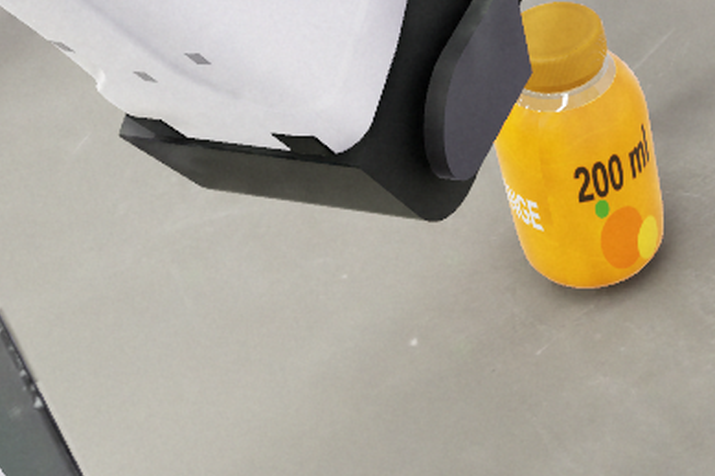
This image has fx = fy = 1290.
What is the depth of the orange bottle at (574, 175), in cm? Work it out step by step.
Actual span: about 6.0 cm
Edge pixels: (507, 193), (653, 156)
Apparent span = sqrt((653 - 507)^2 + (193 - 156)^2) = 151 px
Distance from the camera = focal length * actual span / apparent span = 1290 * 6.0 / 151 = 51.3 cm
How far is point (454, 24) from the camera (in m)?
0.324
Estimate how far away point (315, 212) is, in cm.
60.9
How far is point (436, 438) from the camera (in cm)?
49.1
